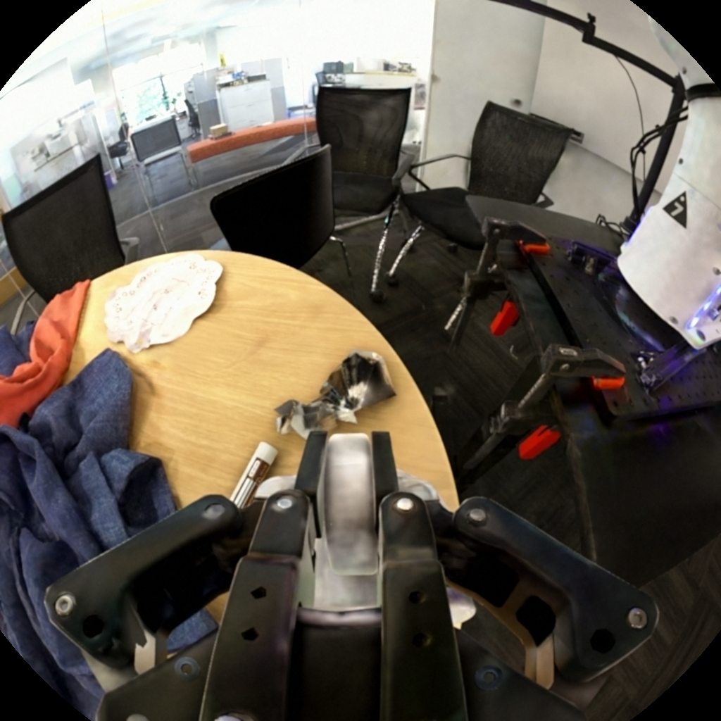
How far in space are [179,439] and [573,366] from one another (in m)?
0.381

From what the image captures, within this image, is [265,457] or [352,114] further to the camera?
[352,114]

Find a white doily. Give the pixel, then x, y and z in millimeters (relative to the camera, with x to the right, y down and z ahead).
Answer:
(166, 327), at (-273, -46, 377)

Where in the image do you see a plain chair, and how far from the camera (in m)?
(280,202), 0.645 m

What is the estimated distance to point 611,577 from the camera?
0.129 feet

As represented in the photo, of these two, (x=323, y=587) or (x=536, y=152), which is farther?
(x=536, y=152)

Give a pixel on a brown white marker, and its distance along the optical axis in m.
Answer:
[257, 474], 0.250 m

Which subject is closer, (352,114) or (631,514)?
(631,514)

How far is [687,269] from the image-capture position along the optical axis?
0.584ft

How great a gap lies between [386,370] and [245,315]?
0.206 meters

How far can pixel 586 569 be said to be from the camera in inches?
1.71

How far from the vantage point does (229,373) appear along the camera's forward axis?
33.6 centimetres

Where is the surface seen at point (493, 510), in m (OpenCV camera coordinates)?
(0.034, 0.038, 0.068)

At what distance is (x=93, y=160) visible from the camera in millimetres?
555

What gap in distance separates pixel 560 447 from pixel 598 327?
0.964 metres

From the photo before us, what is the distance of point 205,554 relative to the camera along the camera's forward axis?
0.233 feet

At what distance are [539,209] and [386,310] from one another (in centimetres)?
96.7

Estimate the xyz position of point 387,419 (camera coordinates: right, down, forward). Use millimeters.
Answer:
(27, 58, 304)

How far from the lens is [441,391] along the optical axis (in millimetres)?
1158

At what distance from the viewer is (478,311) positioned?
4.672 feet
